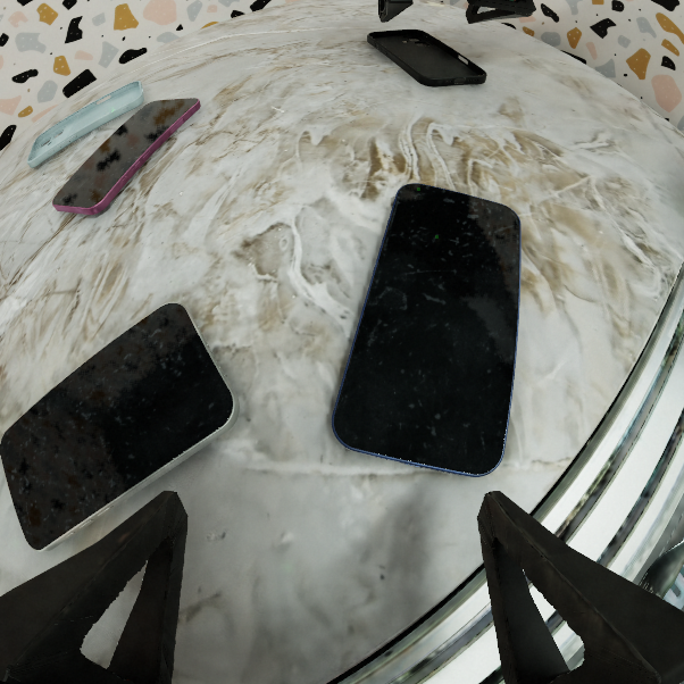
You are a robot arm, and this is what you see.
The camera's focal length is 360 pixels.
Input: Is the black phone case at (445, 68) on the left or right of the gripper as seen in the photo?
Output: right
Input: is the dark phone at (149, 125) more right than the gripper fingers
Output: No.
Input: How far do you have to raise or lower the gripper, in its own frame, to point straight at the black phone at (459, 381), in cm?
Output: up by 1.0
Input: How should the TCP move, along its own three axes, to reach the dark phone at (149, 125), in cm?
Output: left by 16.2 / up by 15.6 / forward by 22.9
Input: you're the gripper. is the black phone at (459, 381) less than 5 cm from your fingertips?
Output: No.
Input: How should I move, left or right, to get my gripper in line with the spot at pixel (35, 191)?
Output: left
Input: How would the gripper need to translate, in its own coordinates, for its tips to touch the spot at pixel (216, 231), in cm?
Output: left by 6.8 / up by 6.4 / forward by 13.4
